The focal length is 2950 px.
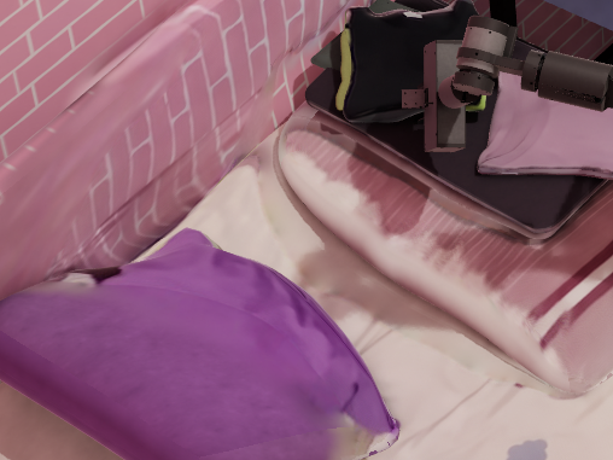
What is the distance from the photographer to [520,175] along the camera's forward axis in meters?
4.352

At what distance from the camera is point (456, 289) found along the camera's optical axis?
4.308m

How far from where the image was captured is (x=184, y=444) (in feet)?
13.413

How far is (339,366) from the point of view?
4.238m

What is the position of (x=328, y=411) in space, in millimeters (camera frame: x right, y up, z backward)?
(32, -258, -4192)

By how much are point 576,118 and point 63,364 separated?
862mm

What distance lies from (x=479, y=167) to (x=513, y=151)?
0.060m

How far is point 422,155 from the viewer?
4.398 meters

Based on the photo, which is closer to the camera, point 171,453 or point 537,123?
point 171,453

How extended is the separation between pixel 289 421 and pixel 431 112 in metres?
0.504

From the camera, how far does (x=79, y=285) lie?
4285 mm

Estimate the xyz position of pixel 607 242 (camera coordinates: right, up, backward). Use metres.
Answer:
(0.436, -0.017, -4.260)

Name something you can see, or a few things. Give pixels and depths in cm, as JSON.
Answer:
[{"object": "purple pillow", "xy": [151, 382], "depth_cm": 413.5}]

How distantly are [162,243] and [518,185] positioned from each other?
21.27 inches

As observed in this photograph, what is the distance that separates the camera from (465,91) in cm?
414.5

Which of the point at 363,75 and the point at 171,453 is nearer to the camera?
the point at 171,453

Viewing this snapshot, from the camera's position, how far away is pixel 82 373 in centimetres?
414.8
